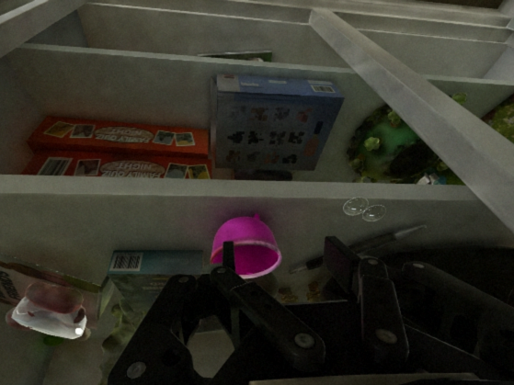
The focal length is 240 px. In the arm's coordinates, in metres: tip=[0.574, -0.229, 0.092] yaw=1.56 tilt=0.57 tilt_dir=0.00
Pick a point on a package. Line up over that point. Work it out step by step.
Package: pixel (11, 277)
Going straight down, the gripper lands at: (268, 206)
Offset right in the image: about -0.255 m
Offset up in the image: about -0.073 m
Image right, in the arm's axes = (cos(yaw), sin(yaw)) = (cos(1.56), sin(1.56)) = (0.011, 1.000)
Image up, in the arm's axes = (-sin(yaw), cos(yaw)) = (-1.000, 0.011)
Move = offset right * image right + offset up * image up = -0.255 * (0.011, 1.000) + (-0.073) * (-1.000, 0.011) = (0.070, -0.256) m
Goal = tip + move = (0.574, -0.229) + (0.070, -0.256) = (0.644, -0.485) m
Distance to move = sqrt(0.070^2 + (-0.256)^2) = 0.265 m
Lined up before the move (within 0.02 m)? 0.265 >= 0.02, so no
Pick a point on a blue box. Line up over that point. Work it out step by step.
Blue box: pixel (248, 132)
Going straight down, the gripper lands at: (268, 206)
Offset right in the image: about 0.007 m, after correcting for the viewing angle (in raw pixels, the point is left of the landing spot)
Offset up in the image: about -0.069 m, after correcting for the viewing angle (in raw pixels, the point is above the landing spot)
Image right, in the arm's axes = (cos(yaw), sin(yaw)) = (cos(1.56), sin(1.56)) = (0.011, 1.000)
Image up, in the arm's axes = (-sin(yaw), cos(yaw)) = (-1.000, 0.011)
Move = offset right * image right + offset up * image up = 0.007 * (0.011, 1.000) + (-0.069) * (-1.000, 0.011) = (0.069, 0.006) m
Goal = tip + move = (0.574, -0.229) + (0.069, 0.006) = (0.643, -0.223) m
Distance to move = sqrt(0.069^2 + 0.006^2) = 0.069 m
Lined up before the move (within 0.02 m)? 0.069 >= 0.02, so no
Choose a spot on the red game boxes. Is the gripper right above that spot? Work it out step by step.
Red game boxes: pixel (55, 133)
Going straight down, the gripper lands at: (268, 206)
Offset right in the image: about -0.301 m
Offset up in the image: about -0.059 m, after correcting for the viewing angle (in raw pixels, the point is above the landing spot)
Image right, in the arm's axes = (cos(yaw), sin(yaw)) = (cos(1.56), sin(1.56)) = (0.011, 1.000)
Image up, in the arm's axes = (-sin(yaw), cos(yaw)) = (-1.000, 0.011)
Move = offset right * image right + offset up * image up = -0.301 * (0.011, 1.000) + (-0.059) * (-1.000, 0.011) = (0.056, -0.302) m
Goal = tip + move = (0.574, -0.229) + (0.056, -0.302) = (0.630, -0.531) m
Distance to move = sqrt(0.056^2 + (-0.302)^2) = 0.307 m
Lined up (within 0.02 m)? 0.307 >= 0.02, so no
